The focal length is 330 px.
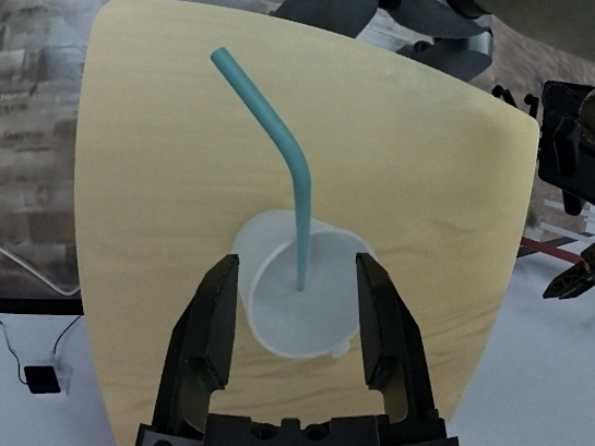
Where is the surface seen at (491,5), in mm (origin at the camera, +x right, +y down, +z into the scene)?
(174, -192, 211)

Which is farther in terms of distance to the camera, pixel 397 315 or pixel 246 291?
pixel 246 291

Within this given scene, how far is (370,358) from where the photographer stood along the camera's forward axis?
9.9cm

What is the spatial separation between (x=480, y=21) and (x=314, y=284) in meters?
0.359

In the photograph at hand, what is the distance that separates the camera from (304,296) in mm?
286

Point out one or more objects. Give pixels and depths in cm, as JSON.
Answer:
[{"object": "black power adapter", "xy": [37, 376], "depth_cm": 47.3}, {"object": "teal bent straw", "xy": [229, 64], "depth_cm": 11.2}]

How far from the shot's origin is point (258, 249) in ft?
0.690

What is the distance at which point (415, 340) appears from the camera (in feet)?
0.312

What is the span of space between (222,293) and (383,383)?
0.205 feet

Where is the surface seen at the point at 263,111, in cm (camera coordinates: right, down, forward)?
(-1.2, -4.0, 11.4)

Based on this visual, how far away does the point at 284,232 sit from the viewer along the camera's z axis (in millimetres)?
207

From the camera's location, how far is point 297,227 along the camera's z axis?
0.163 m

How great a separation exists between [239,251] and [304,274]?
0.167ft

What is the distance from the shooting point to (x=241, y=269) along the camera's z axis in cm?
22.1

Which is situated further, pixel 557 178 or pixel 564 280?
pixel 557 178

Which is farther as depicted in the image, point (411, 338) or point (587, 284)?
point (587, 284)

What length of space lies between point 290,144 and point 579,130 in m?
1.510

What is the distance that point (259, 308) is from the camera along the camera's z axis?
257 millimetres
